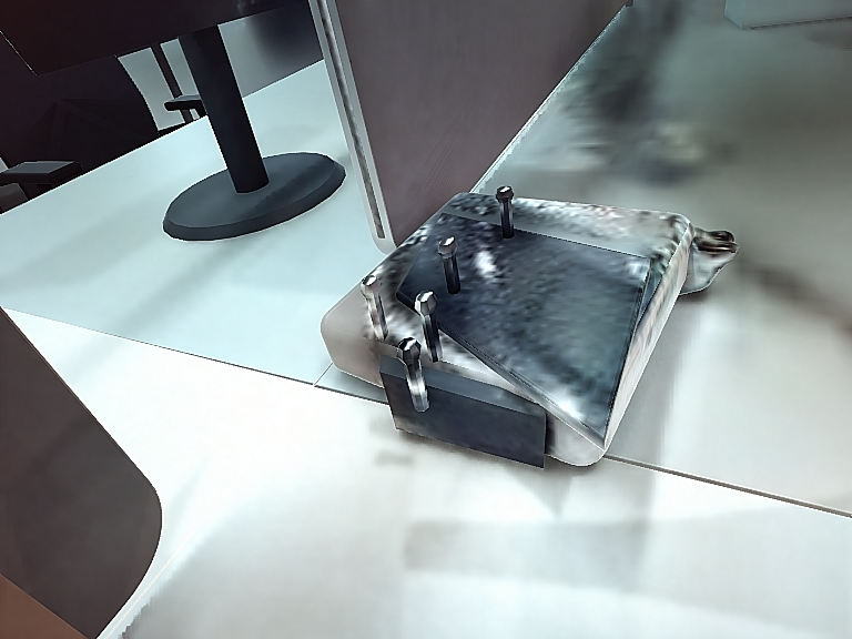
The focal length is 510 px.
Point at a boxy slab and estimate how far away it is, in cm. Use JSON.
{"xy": [561, 353], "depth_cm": 22.0}
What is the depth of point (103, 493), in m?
0.186
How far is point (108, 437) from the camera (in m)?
0.184
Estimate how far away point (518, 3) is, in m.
0.485
